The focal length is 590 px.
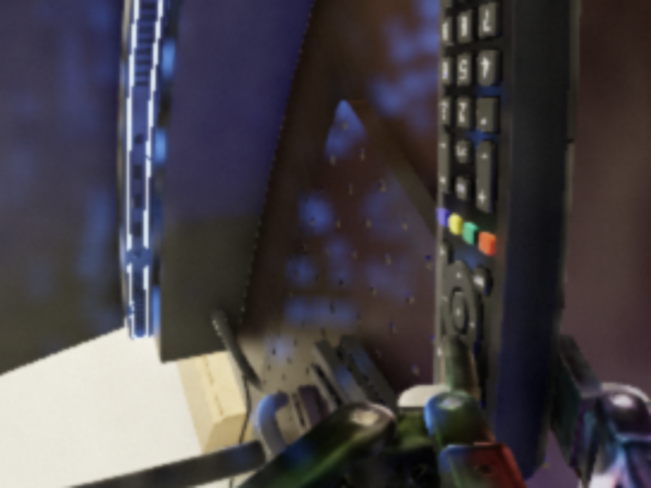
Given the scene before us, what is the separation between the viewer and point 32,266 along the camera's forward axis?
0.451 m

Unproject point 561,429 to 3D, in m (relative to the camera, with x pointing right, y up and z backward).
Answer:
(0.060, -0.047, -0.138)

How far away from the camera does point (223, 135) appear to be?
0.419 metres

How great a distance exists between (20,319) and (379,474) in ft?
1.526

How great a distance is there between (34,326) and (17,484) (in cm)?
133.6

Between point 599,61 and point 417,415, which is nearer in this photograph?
point 417,415

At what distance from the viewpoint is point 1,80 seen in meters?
0.328

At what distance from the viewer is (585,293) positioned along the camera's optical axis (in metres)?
0.194

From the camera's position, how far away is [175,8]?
345 millimetres

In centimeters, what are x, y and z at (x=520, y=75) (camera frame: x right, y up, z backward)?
(4.1, 3.7, -12.0)

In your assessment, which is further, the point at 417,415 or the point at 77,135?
the point at 77,135

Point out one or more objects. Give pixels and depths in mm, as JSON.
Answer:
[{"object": "remote control", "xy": [503, 41], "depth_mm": 122}]

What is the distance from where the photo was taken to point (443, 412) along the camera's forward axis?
0.379 ft

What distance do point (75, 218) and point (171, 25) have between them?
0.584ft

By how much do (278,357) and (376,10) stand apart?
28.4 centimetres

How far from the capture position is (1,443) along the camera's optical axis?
1.537m

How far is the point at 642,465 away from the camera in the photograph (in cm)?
8.5
